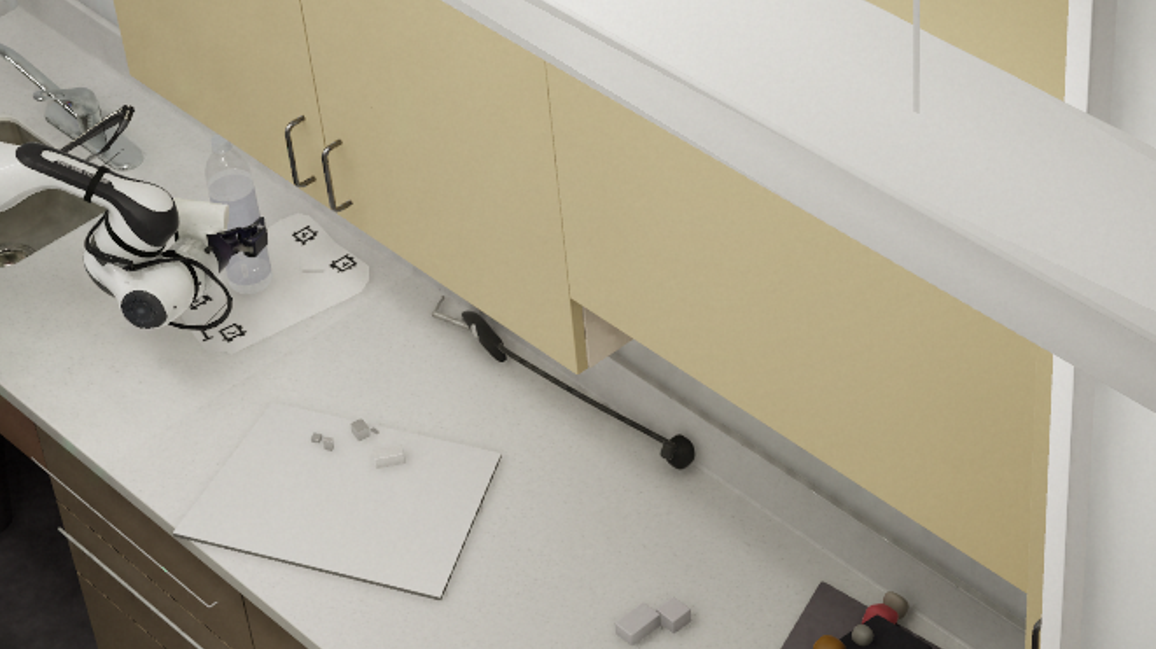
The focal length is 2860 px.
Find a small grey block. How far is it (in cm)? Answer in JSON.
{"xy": [674, 607], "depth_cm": 394.9}
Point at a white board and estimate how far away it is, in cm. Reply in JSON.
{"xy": [270, 485], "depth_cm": 424.1}
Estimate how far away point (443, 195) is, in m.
3.647
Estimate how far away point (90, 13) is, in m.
5.054
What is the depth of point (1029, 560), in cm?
303.2
